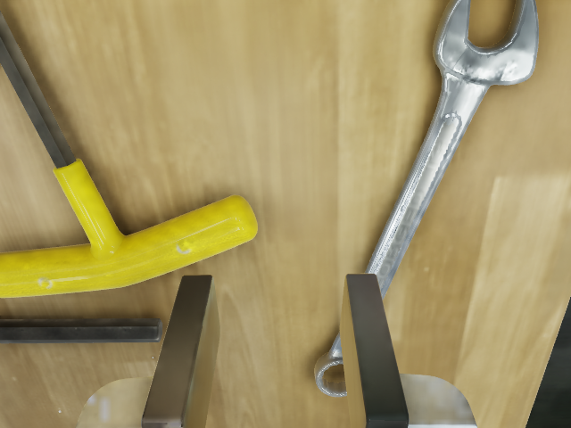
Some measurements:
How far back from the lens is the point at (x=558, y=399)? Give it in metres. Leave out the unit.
1.338
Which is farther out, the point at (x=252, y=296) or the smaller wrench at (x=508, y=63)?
point at (x=252, y=296)
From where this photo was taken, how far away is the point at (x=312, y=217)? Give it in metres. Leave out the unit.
0.161
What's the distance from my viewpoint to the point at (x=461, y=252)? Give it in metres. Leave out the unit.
0.169
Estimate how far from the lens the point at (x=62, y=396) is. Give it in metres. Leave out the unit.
0.209
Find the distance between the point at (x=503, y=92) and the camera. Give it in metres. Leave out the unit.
0.139
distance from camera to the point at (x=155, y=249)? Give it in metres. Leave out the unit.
0.149
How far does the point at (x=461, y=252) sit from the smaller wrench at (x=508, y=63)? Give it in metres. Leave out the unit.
0.071
